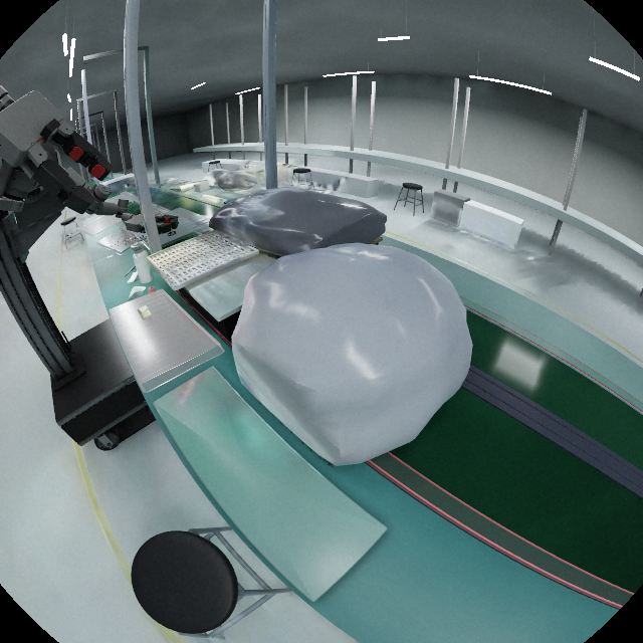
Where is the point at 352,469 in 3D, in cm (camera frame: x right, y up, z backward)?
(5.1, -24.9, -43.4)

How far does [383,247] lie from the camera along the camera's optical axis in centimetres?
56.0

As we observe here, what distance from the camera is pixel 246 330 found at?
1.550ft

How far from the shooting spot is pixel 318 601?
0.857ft

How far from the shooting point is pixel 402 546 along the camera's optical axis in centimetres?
32.6

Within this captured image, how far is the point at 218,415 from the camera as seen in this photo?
0.49 m

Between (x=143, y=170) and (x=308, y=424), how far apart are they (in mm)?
930

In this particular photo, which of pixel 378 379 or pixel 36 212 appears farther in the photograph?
pixel 36 212

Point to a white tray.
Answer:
[212, 251]

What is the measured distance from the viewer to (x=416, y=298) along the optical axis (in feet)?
1.49

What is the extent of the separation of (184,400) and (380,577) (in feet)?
1.55

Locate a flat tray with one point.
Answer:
(156, 363)

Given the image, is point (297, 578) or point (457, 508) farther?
point (457, 508)

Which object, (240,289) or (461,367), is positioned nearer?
(461,367)

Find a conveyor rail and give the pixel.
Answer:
[511,405]

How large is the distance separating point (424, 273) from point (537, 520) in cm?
51.6

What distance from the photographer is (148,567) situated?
42.7 cm

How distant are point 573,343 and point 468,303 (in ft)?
1.33

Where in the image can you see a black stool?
(175,591)

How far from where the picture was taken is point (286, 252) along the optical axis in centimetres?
73.6

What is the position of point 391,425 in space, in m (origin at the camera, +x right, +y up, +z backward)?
(0.100, -0.148, -0.382)
